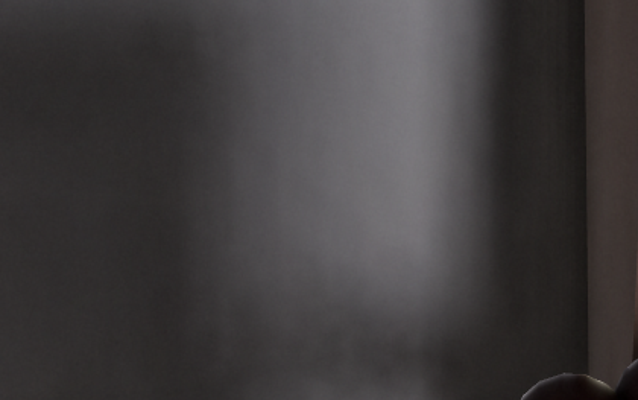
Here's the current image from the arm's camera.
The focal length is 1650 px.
Along the camera's viewing axis, the spot at pixel x=506, y=181 is 14 centimetres out.
The picture puts the spot at pixel x=497, y=44 at a depth of 14 centimetres.
Between the spot at pixel x=208, y=12 and the spot at pixel x=609, y=49, the object deeper in the scene is the spot at pixel x=208, y=12.
The spot at pixel x=286, y=140 lies at roughly 14 centimetres from the camera.
Judging by eye, the spot at pixel x=15, y=374 is 14 centimetres from the camera.
